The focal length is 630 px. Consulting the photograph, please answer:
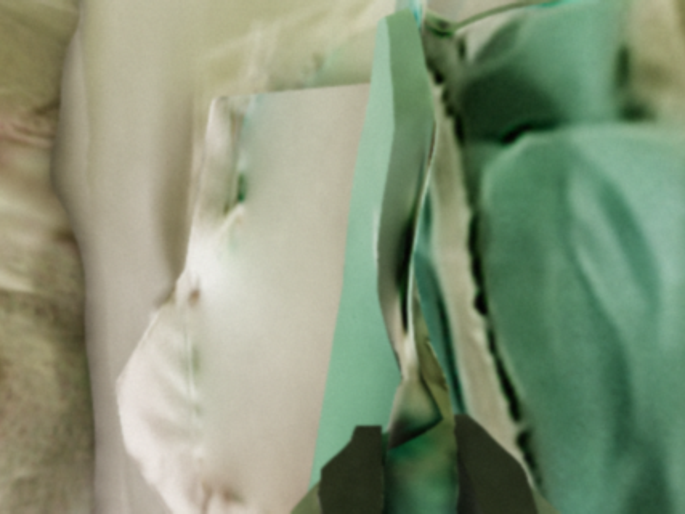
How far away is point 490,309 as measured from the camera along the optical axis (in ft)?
0.50

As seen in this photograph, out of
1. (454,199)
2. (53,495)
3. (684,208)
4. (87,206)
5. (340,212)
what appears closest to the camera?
(684,208)

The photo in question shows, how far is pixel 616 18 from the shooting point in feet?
0.47

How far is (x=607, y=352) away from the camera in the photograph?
0.14 metres

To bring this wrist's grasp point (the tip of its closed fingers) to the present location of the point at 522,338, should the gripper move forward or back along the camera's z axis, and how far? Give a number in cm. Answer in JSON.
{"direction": "forward", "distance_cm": 5.0}

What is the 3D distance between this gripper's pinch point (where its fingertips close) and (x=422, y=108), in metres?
0.06

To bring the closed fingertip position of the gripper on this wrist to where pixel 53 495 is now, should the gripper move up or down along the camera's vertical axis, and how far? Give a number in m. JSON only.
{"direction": "down", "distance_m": 0.071}

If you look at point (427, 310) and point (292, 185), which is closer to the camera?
point (427, 310)

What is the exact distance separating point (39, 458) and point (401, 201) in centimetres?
23.3

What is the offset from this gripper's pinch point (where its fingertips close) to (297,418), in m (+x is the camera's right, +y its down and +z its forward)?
(-0.024, 0.018, 0.096)

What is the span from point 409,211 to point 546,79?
0.07 metres

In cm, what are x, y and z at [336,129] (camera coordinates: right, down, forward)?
(-0.2, -3.9, 19.3)

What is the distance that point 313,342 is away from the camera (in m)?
0.19

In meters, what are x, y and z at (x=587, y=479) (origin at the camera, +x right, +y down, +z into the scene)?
(0.053, 0.048, 0.137)

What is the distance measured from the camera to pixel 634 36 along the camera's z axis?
14.1 centimetres

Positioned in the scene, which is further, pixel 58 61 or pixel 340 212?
pixel 58 61

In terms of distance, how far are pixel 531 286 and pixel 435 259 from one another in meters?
0.03

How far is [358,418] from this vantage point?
4.69 inches

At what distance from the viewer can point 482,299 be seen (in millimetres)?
154

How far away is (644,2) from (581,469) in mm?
104

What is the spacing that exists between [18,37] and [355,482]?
316mm

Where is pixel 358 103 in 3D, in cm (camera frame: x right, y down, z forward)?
(0.5, -4.6, 18.9)

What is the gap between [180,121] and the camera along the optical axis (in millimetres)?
279

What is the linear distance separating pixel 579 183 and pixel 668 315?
1.33 inches

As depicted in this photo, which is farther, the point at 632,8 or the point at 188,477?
the point at 188,477

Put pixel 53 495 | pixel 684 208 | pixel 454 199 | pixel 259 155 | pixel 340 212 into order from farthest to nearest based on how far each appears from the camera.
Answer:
pixel 53 495
pixel 259 155
pixel 340 212
pixel 454 199
pixel 684 208

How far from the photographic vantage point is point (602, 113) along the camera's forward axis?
0.14 meters
